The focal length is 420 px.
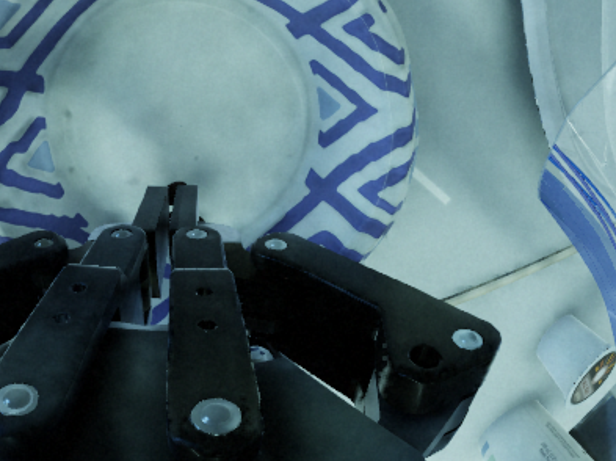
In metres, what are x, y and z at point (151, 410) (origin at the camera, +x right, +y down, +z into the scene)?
(-0.020, 0.026, 0.052)

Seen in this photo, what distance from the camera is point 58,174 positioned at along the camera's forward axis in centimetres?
13.4

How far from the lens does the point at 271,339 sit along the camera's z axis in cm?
9.9

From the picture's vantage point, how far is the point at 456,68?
6.18 inches

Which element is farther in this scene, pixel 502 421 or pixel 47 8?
pixel 502 421

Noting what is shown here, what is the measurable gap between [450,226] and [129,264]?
0.15 metres

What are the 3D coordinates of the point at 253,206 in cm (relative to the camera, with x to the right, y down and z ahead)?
(-2.2, -1.0, 16.2)

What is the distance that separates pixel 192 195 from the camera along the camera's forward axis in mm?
126

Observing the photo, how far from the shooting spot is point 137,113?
0.14 metres

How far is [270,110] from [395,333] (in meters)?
0.10

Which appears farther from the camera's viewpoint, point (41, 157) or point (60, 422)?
point (41, 157)

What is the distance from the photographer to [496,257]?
207 mm

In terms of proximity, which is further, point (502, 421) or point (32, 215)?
point (502, 421)

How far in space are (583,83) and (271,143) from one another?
164 millimetres

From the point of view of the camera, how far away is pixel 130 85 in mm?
131

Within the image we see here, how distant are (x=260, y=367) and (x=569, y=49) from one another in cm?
19.9

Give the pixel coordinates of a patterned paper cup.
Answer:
(539, 457)

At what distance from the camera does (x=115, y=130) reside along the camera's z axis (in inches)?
5.39
